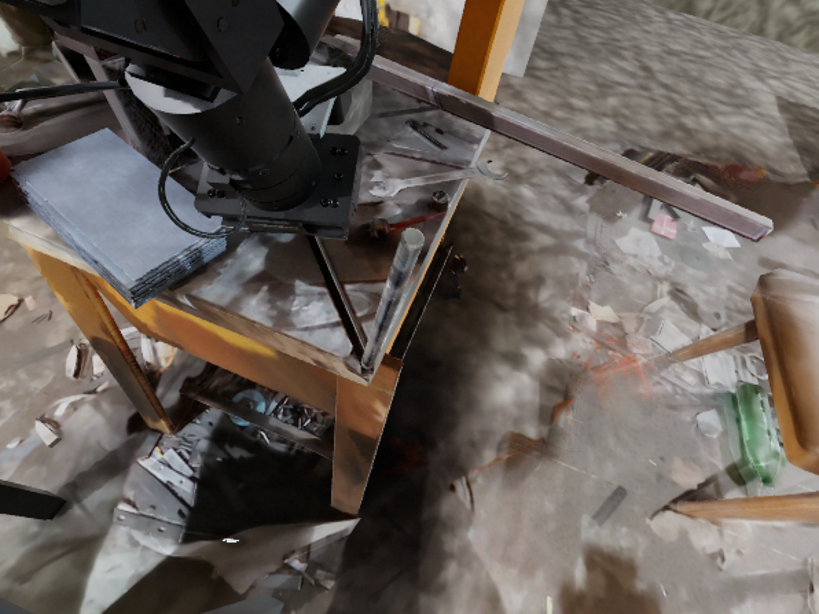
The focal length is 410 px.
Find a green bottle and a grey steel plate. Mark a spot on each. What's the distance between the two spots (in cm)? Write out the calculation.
Green bottle: at (748, 401), depth ≈ 123.9 cm
Grey steel plate: at (127, 183), depth ≈ 41.1 cm
Difference across the image ≈ 135.5 cm
Depth difference = 123.9 - 41.1 = 82.8 cm
Total distance = √(difference across the image² + depth difference²) = √(135.5² + 82.8²) = 158.8 cm
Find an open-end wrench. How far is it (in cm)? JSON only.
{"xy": [392, 187], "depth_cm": 50.1}
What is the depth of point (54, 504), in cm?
85.1
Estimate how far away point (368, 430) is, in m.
0.61
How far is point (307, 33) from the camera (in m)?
0.20
